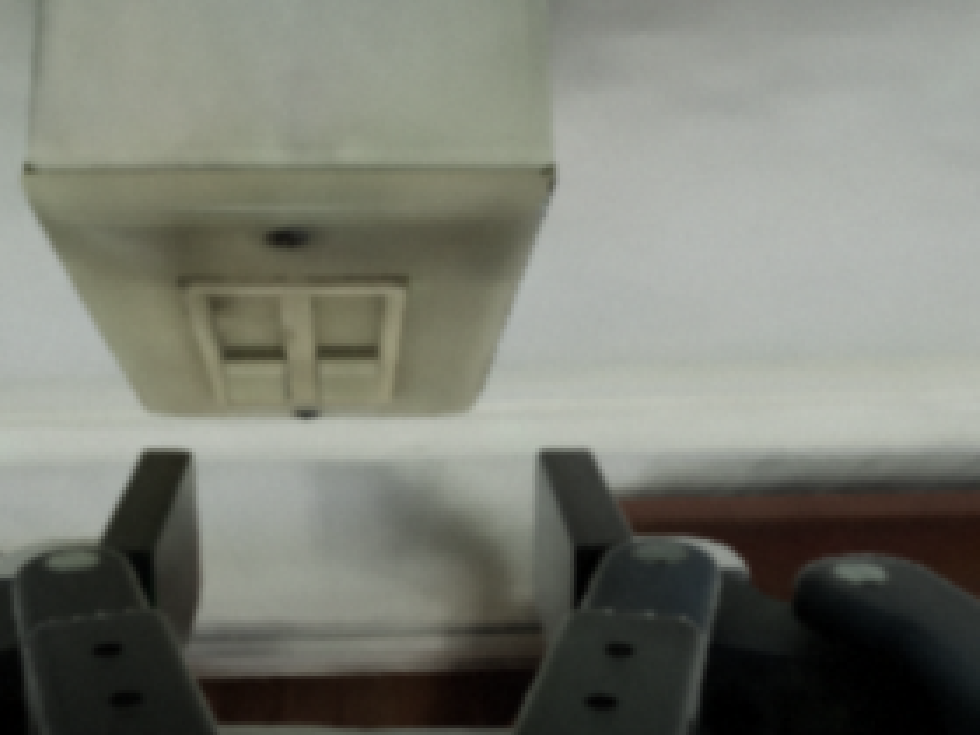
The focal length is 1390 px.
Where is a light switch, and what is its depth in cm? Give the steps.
Pixel: (253, 183)
Opposite edges: (28, 148), (552, 138)
Span in pixels = √((552 - 28)² + (148 - 138)²) = 524 px
Real span ≈ 6.8 cm
Distance from the camera = focal length · real span / span in pixels = 1390 · 6.8 / 524 = 18.0 cm
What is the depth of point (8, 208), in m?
0.302
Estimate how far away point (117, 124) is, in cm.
18.2
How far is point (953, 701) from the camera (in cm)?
11.8
